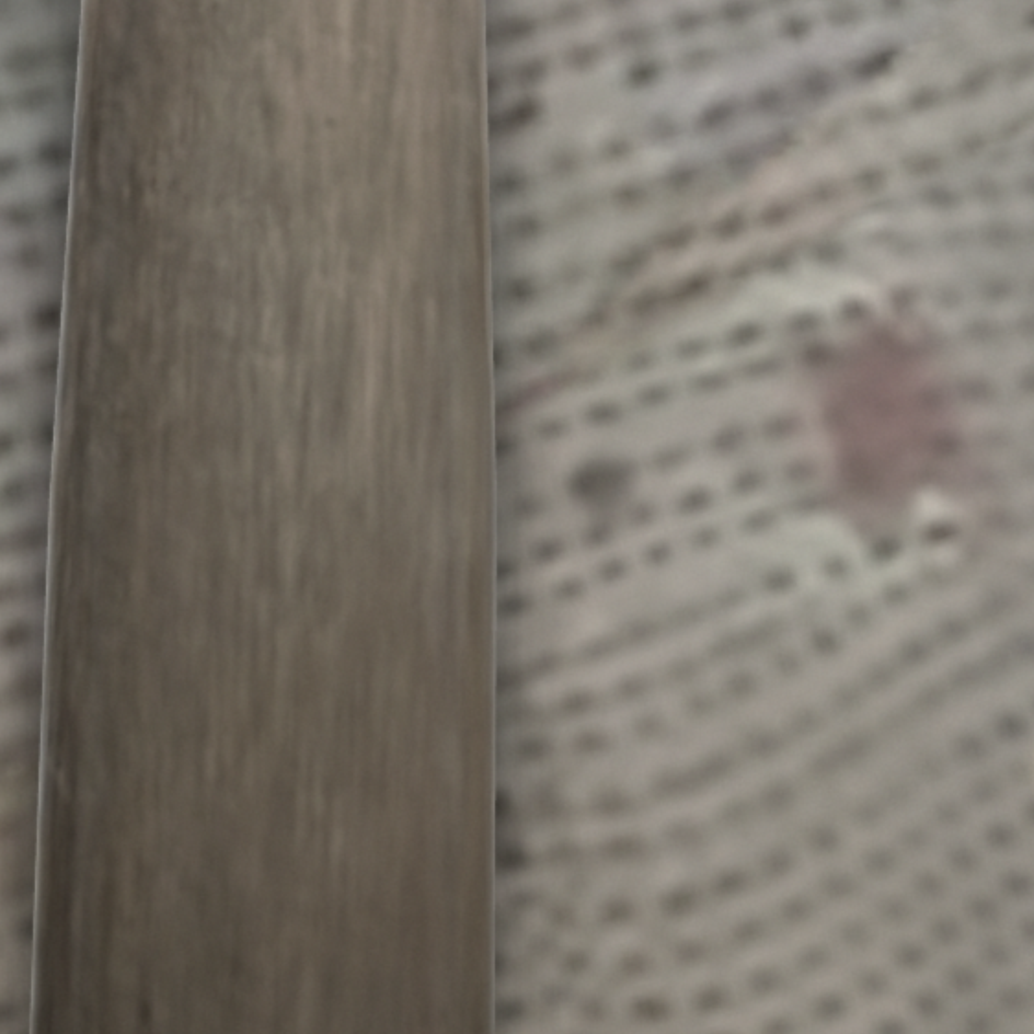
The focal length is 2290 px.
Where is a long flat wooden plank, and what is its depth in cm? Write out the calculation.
Location: (273, 499)
Endpoints: (46, 580), (496, 582)
Apparent size = √((496 - 46)² + (582 - 580)²) = 450 px
Real size ≈ 3.2 cm
Distance = focal length × real size / apparent size = 2290 × 3.2 / 450 = 16.3 cm
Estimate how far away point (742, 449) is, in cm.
19.0
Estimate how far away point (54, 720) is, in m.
0.158
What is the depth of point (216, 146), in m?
0.162
